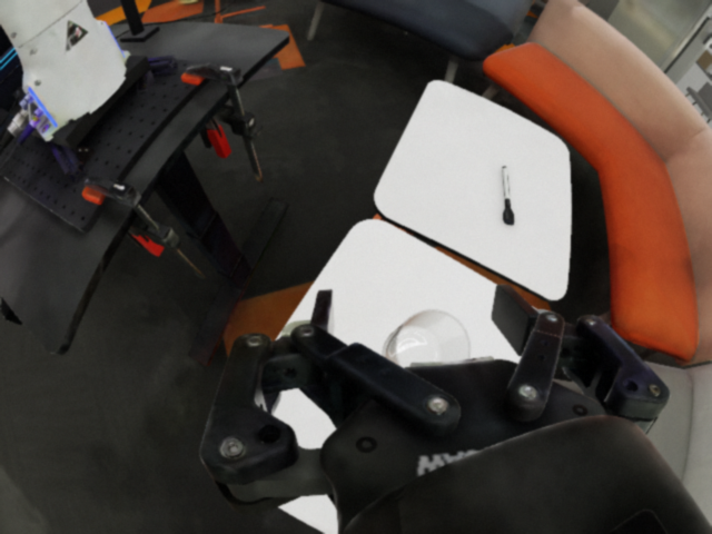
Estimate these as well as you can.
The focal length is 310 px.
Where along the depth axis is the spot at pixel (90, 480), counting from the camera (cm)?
It's about 67.6 cm away.

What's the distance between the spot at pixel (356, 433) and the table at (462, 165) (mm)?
518 mm

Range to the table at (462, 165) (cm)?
I'd estimate 50.3 cm.

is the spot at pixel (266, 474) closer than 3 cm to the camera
no

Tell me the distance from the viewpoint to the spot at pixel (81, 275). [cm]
It's 25.6 cm away.

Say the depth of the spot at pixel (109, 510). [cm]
Roughly 64.8 cm.

